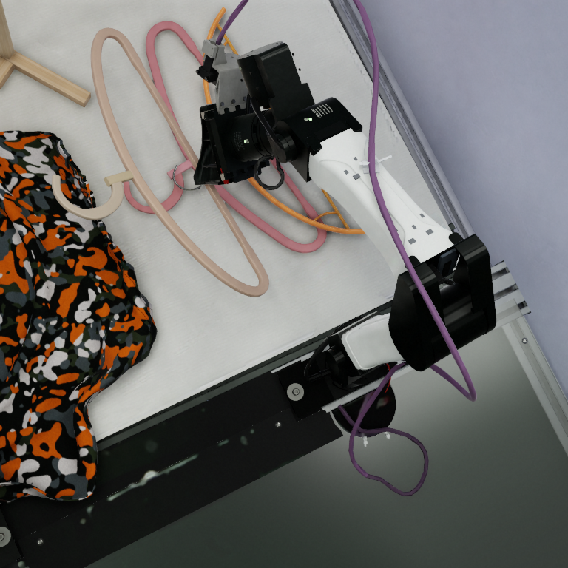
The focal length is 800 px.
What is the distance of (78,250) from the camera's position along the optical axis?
44.97 inches

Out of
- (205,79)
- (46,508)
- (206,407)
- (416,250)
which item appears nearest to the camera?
(416,250)

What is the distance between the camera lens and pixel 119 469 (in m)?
1.099

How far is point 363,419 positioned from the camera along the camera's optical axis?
118.2cm

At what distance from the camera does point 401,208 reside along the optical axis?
801 mm

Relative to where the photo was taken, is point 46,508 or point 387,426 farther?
point 387,426

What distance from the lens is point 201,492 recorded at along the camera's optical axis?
111.0cm

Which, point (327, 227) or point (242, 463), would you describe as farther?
point (327, 227)

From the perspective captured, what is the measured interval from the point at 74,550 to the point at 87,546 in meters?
0.017

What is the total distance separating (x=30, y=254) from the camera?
1.121 metres

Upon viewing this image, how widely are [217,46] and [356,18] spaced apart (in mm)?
477

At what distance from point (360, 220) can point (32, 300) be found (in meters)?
0.521

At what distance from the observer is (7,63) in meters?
1.173

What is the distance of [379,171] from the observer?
0.823 metres

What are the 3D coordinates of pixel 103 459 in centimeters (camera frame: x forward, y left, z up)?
(109.8, 24.6, -24.0)

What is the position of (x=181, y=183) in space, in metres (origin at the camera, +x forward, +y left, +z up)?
(1.195, 0.152, 0.149)

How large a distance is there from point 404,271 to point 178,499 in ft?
1.731
